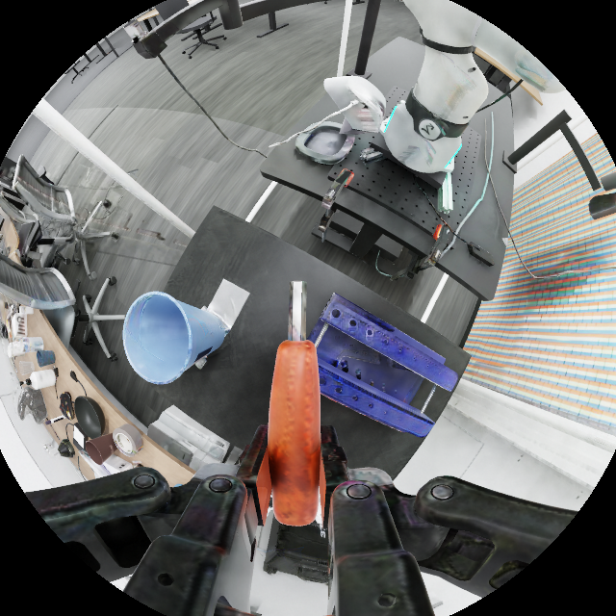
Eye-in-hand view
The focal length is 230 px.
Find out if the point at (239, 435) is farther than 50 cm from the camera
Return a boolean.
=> False
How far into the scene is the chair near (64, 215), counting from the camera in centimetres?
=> Approximately 83.7 cm.
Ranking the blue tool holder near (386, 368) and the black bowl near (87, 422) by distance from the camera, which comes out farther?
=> The black bowl.
